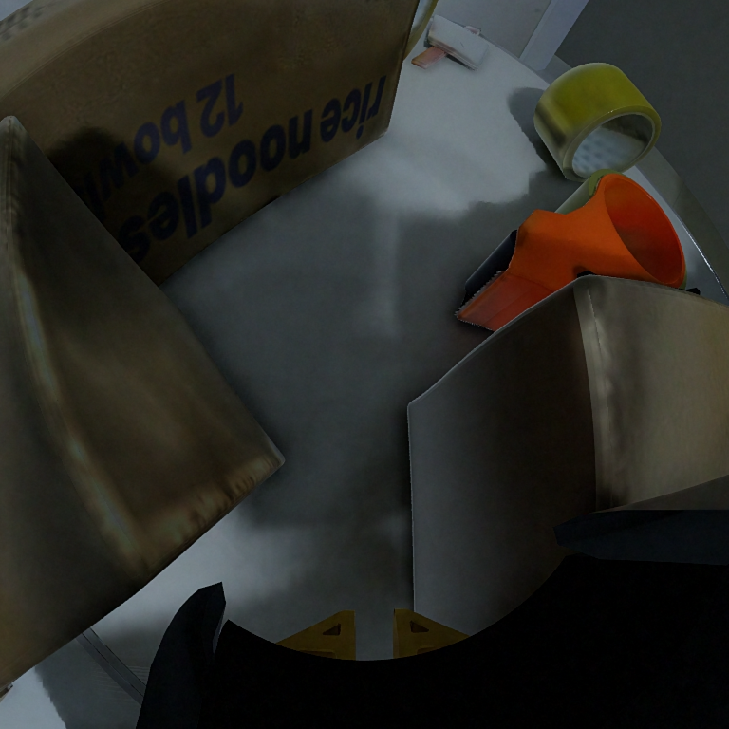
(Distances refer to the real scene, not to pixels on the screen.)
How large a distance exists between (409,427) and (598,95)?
9.75 inches

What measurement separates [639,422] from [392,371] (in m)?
0.135

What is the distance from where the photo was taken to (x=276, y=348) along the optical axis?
16.9 cm

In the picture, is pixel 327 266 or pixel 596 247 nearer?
pixel 596 247

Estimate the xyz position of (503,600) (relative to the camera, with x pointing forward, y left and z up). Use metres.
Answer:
(0.068, -0.033, -0.056)

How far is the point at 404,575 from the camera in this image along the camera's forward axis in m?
0.154

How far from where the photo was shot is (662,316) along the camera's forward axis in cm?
4.8

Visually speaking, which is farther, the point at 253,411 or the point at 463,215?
the point at 463,215

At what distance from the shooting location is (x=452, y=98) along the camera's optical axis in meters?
0.232

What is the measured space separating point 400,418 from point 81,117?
7.04 inches

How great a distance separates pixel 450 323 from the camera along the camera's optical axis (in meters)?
0.185

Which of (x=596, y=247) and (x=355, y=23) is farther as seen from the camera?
(x=596, y=247)

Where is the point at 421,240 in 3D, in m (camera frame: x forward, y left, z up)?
(0.194, -0.033, 0.070)

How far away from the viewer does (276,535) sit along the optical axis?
150 millimetres

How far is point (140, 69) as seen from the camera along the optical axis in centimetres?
6.9

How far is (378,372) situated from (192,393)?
3.96 inches

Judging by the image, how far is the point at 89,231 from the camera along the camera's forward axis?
0.235 feet
